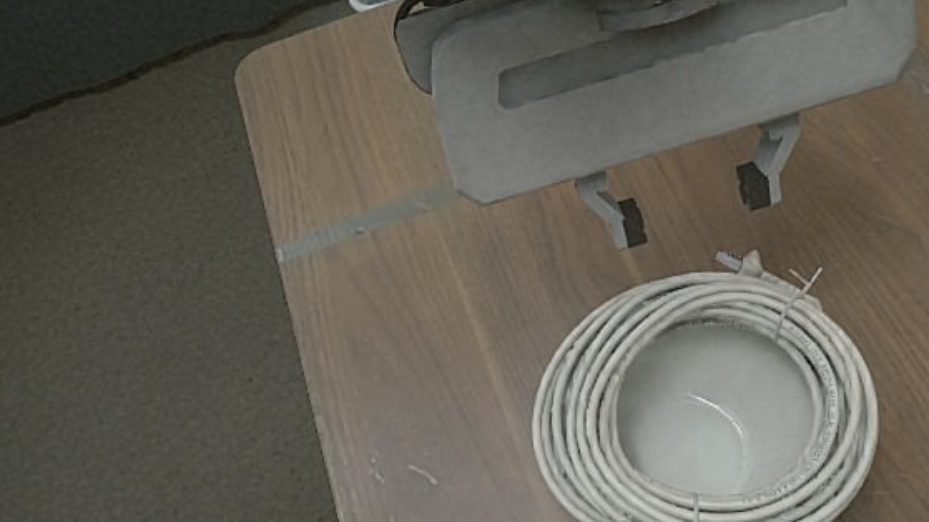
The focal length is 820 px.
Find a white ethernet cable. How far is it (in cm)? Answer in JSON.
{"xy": [768, 511], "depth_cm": 35.1}
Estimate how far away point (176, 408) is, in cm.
152.2
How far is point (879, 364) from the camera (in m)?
0.476
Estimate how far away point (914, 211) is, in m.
0.523
